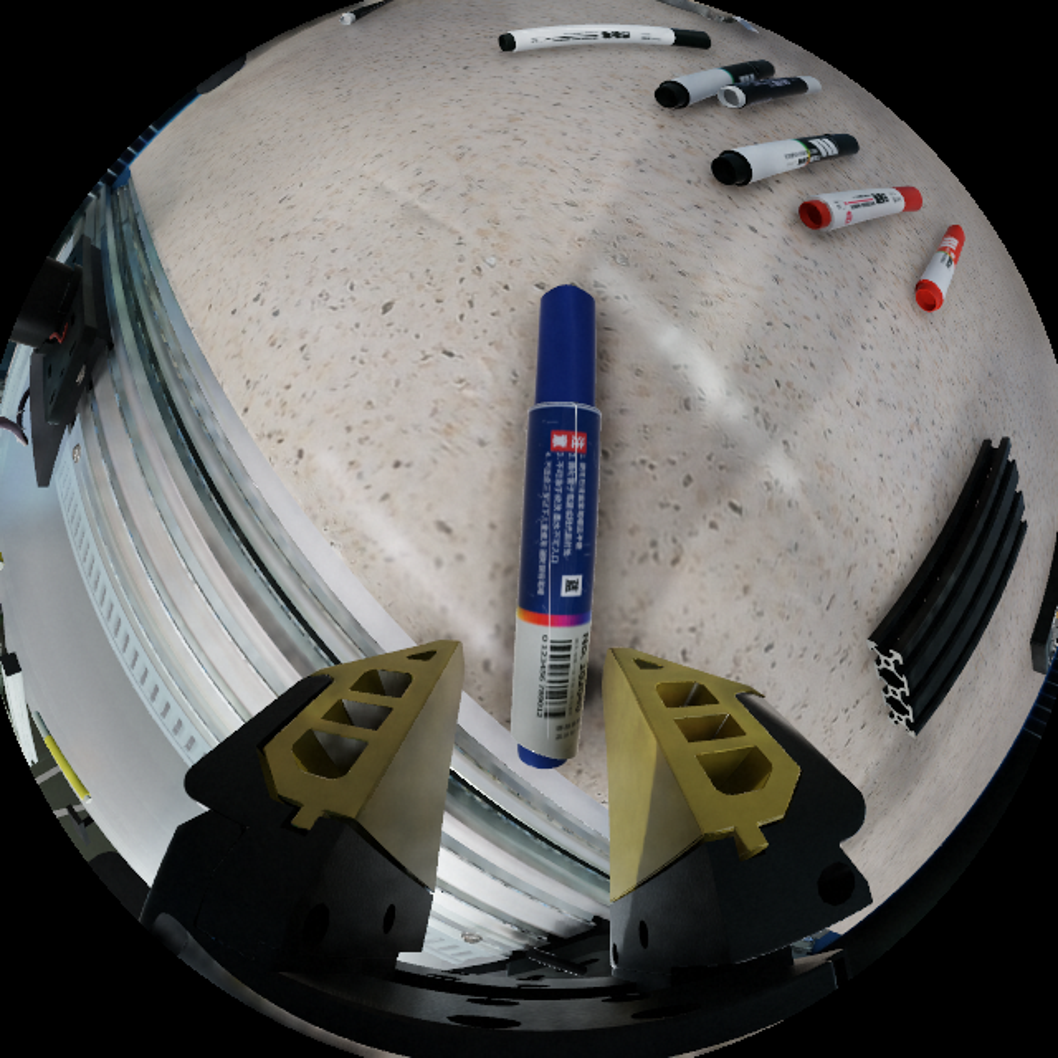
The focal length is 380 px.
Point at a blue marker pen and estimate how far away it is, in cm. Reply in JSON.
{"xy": [538, 728], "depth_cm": 8.8}
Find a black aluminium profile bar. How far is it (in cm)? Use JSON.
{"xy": [906, 647], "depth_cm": 8.3}
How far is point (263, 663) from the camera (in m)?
0.119
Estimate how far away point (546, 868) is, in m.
0.117
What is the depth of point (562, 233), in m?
0.098
